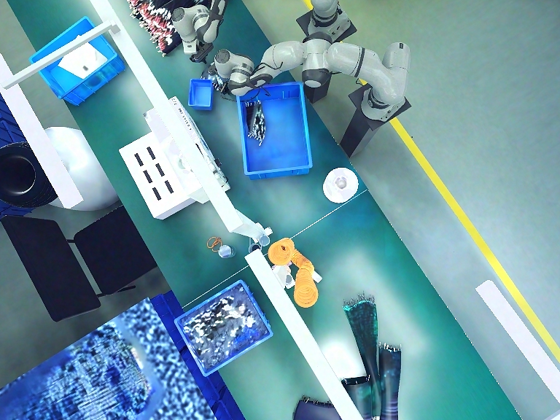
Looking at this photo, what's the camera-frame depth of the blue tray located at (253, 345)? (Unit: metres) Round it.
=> ~1.6 m
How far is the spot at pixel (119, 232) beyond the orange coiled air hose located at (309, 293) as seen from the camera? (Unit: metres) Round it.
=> ~1.1 m
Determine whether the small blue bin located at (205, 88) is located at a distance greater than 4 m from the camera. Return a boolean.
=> false
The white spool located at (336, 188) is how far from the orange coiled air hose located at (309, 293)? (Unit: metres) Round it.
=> ~0.8 m
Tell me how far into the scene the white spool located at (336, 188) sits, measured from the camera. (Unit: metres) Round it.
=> ~1.7 m
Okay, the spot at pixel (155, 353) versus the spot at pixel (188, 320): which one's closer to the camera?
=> the spot at pixel (188, 320)
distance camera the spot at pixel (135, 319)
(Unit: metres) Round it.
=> ~2.1 m
